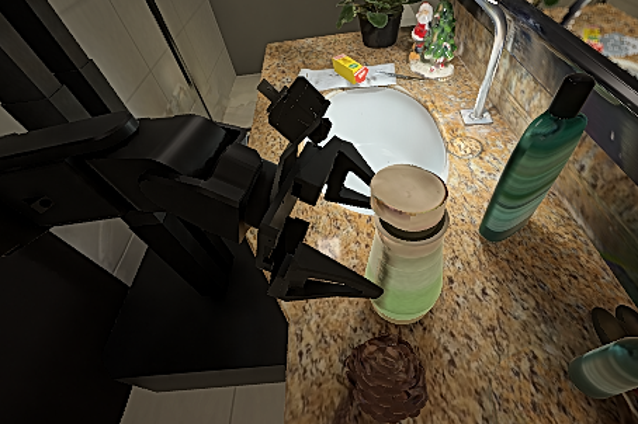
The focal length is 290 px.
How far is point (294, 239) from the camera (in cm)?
25.1
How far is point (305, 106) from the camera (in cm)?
16.1
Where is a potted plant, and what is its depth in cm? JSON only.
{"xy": [377, 35], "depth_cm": 70.7}
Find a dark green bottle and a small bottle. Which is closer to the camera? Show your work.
Dark green bottle: pixel (543, 167), depth ≈ 27.0 cm
Small bottle: pixel (612, 374), depth ≈ 22.5 cm
Depths: 22.5 < 27.0
Answer: small bottle
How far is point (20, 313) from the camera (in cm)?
71.0
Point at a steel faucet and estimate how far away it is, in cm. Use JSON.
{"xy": [478, 111], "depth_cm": 50.7}
